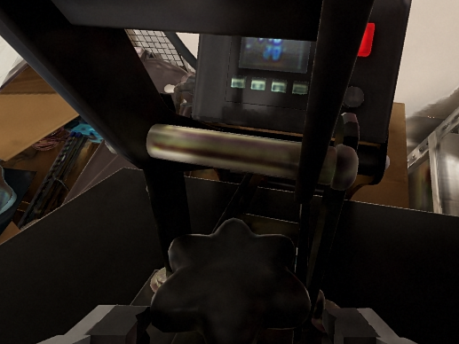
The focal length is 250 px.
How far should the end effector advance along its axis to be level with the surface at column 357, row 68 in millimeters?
87 millimeters
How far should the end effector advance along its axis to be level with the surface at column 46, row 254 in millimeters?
113 millimeters
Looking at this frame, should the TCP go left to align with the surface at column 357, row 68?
no
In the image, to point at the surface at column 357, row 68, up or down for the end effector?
up
